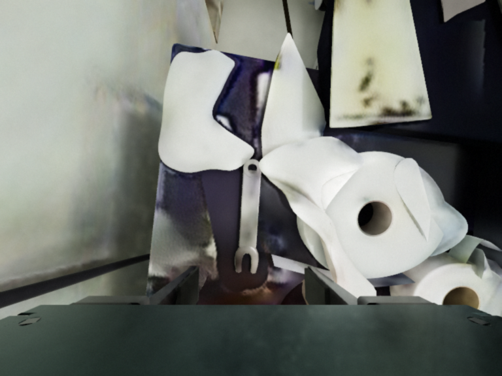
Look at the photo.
**Question:** Tell me whether the white sheet at pixel x=297, y=100 sits left of the fingers.
**Answer:** no

**Question:** Tell me whether the white rag at pixel x=181, y=134 sits left of the fingers.
**Answer:** yes

**Question:** Tell me whether pixel x=290, y=251 sits left of the fingers.
**Answer:** no

**Question:** Tell me whether pixel x=222, y=241 sits left of the fingers.
**Answer:** yes

**Question:** Tell me whether pixel x=220, y=168 sits left of the fingers.
**Answer:** yes

**Question:** does the gripper's pointing line pass within 0.03 m of the steel spanner at pixel x=251, y=212
**Answer:** no

**Question:** If I'm looking through this camera, how far away is the steel spanner at pixel x=251, y=212?
**Answer:** 0.208 m

